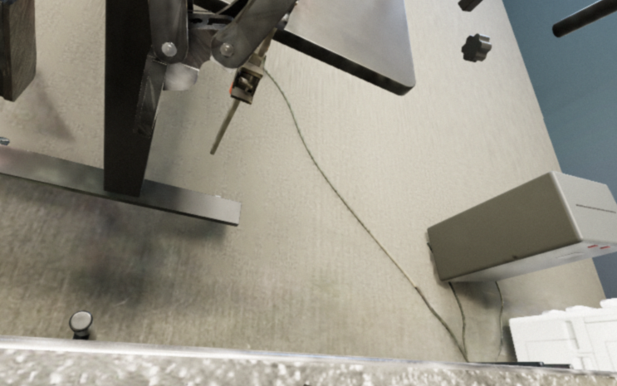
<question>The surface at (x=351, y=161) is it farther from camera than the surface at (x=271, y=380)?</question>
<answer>Yes.</answer>
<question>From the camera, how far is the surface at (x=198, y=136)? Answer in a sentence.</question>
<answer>The depth is 110.8cm.</answer>
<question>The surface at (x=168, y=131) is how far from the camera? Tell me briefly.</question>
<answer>106.6cm from the camera.</answer>
